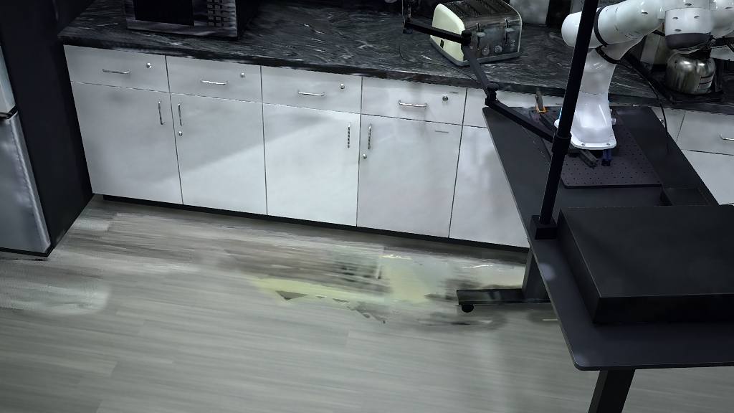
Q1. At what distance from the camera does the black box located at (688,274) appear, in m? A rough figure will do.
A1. 2.0

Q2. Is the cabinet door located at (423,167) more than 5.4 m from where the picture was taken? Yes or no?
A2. no

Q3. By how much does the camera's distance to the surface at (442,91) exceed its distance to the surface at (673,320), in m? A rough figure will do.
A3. 1.1

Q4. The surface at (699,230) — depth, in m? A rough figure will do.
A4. 2.1

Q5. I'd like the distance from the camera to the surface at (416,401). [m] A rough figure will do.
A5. 2.9

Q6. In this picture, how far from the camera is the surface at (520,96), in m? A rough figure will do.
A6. 3.0

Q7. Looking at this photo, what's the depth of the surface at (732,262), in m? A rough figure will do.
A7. 2.0

